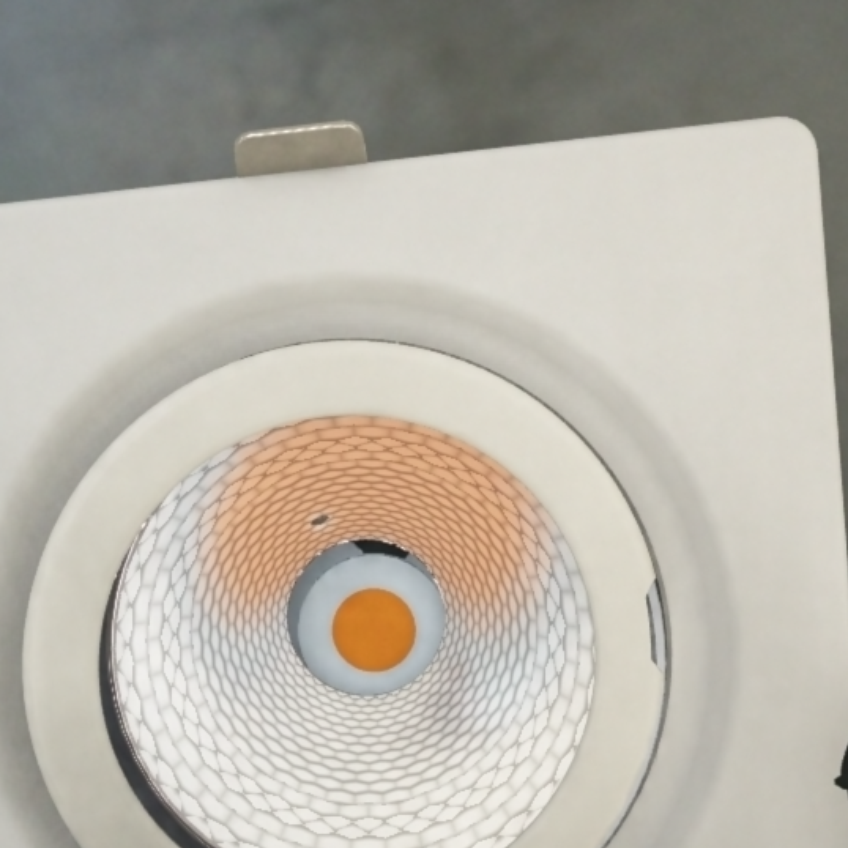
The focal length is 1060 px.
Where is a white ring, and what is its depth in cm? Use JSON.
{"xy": [122, 473], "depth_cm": 13.4}
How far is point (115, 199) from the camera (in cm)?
14.2
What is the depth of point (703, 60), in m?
0.230
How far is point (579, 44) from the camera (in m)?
0.231
